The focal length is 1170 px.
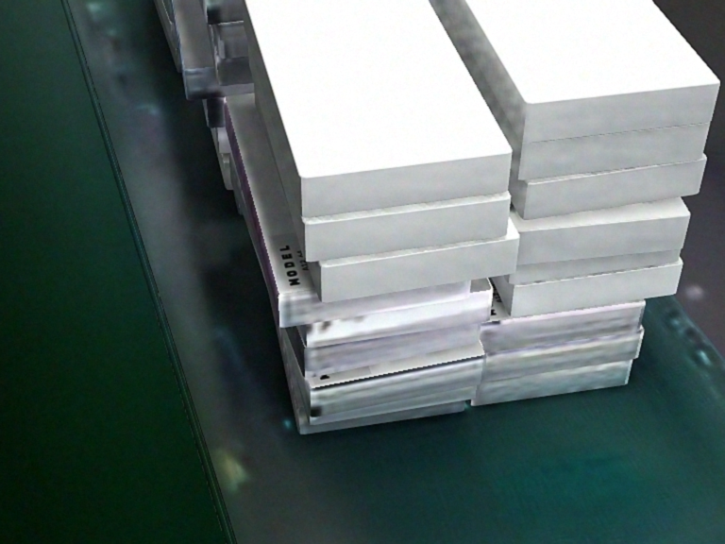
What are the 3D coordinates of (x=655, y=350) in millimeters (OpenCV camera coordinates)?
(195, 53, 781)

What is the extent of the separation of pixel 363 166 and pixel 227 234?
0.327m

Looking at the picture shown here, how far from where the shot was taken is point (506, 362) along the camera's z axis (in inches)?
28.03

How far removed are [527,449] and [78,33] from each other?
62.1 cm

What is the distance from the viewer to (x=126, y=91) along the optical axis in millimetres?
1018

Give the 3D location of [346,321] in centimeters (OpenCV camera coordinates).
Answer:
(-0.8, 2.7, 63.3)

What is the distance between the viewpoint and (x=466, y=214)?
1.918ft

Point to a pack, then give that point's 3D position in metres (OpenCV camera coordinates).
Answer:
(465, 358), at (0.059, 0.049, 0.670)

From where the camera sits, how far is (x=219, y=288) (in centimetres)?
82.3

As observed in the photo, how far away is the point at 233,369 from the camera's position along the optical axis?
76.3cm

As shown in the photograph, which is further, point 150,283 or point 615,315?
point 150,283

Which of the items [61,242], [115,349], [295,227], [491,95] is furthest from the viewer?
[61,242]

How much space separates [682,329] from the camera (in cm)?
79.7

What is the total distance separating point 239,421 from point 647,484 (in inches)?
9.84

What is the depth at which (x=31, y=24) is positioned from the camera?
1.109 m

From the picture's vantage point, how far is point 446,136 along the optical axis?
0.579 metres

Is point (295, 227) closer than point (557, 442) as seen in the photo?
Yes

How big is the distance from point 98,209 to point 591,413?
15.87 inches
